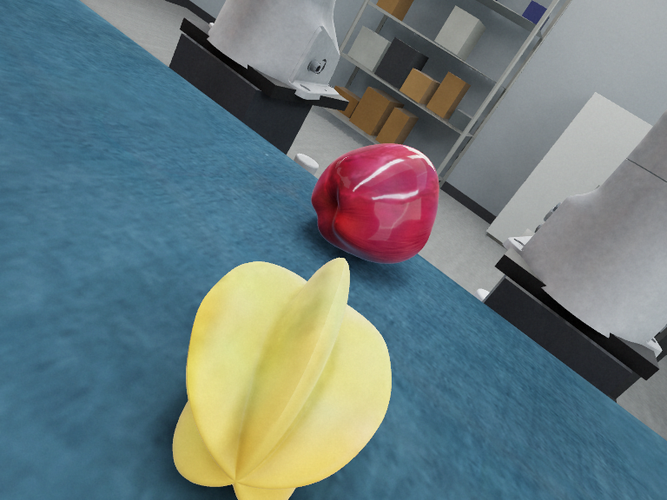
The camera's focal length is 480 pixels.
Which of the two, the red apple at [375, 207] or the ribbed yellow fruit at [251, 358], is further from the camera? The red apple
i need the depth for point [248, 487] 126 millimetres
depth from camera for point [545, 305] 475 millimetres
